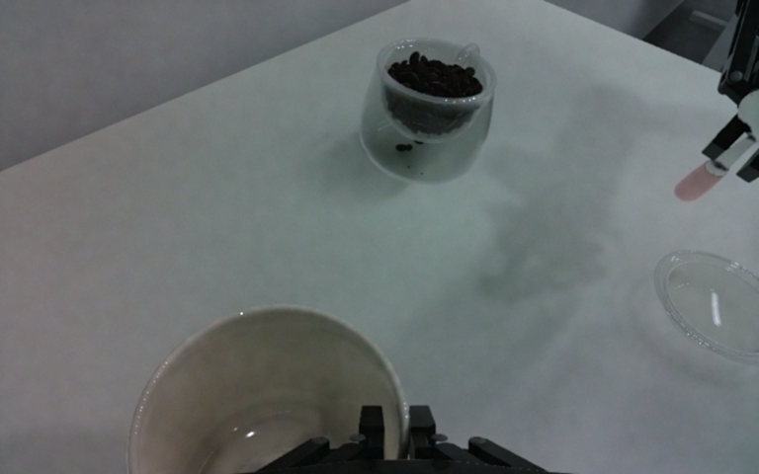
gripper axis vs the glass at pixel column 458, row 135: inside 2 in? Return a boolean.

false

Looking at the gripper, is the clear glass saucer at pixel column 702, row 283 off to its left or its right?

right

How far does the hand need to go straight ahead to be even with the clear glass saucer at pixel column 702, row 283?

about 7.8 in

Report the distance the glass at pixel column 458, row 135 lies ahead of the fingertips along the gripper's heading.

about 7.5 in

